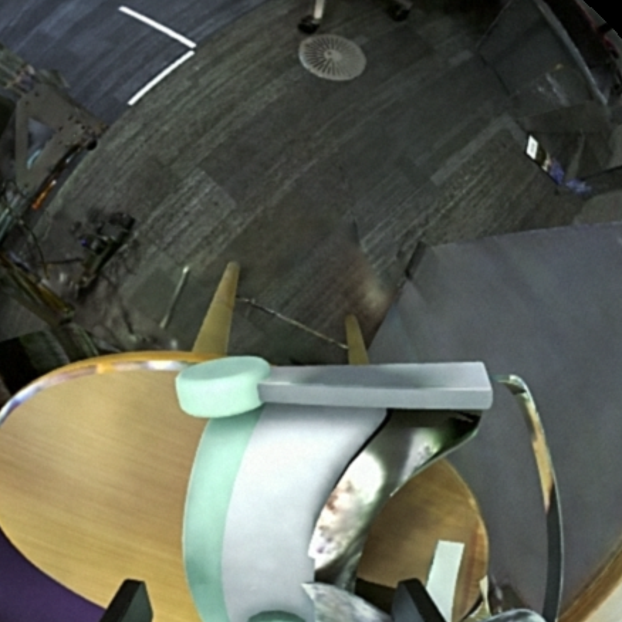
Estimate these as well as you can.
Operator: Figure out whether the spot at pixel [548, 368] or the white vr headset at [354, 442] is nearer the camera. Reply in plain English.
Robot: Of the white vr headset at [354, 442] and the spot at pixel [548, 368], nearest the camera position is the white vr headset at [354, 442].
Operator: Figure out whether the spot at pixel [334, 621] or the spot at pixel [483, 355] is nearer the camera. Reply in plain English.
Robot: Of the spot at pixel [483, 355] and the spot at pixel [334, 621], nearest the camera position is the spot at pixel [334, 621].
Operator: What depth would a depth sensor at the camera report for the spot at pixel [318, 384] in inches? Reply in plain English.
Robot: In camera coordinates, the spot at pixel [318, 384] has a depth of 3.8 inches.
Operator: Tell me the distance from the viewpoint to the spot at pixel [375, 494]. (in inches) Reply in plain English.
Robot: The range from the camera to the spot at pixel [375, 494] is 3.6 inches.
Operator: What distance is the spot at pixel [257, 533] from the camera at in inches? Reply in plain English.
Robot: The camera is separated from the spot at pixel [257, 533] by 3.6 inches.
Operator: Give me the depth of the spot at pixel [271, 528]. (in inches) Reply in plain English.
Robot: The spot at pixel [271, 528] lies at roughly 3.6 inches from the camera.
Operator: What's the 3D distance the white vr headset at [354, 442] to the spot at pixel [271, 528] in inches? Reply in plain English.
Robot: The white vr headset at [354, 442] and the spot at pixel [271, 528] are 1.6 inches apart.
